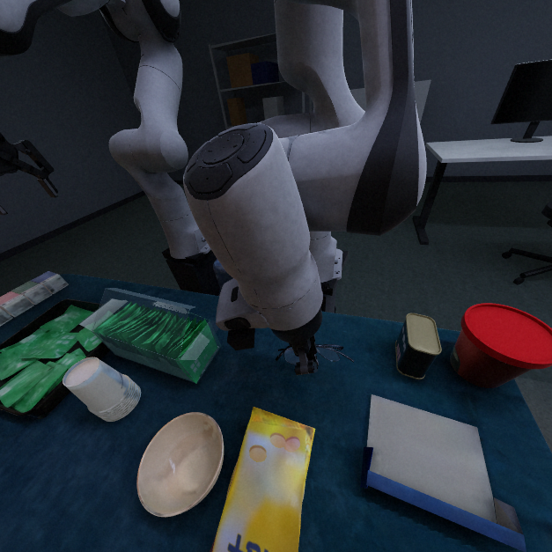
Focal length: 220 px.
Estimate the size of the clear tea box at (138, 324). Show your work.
Real size ≈ 27.3 cm
Endpoints: (96, 310), (217, 352)
Size in the image = √((217 − 96)² + (352 − 310)²) = 128 px
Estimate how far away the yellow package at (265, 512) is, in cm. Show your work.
Real size ≈ 9.4 cm
Endpoints: (222, 509), (300, 516)
Size in the image = √((300 − 222)² + (516 − 509)²) = 78 px
Depth = focal length × real size / size in the image = 220 × 9.4 / 78 = 26.5 cm
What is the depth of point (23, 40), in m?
0.342
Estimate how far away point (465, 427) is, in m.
0.352
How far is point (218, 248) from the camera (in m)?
0.167
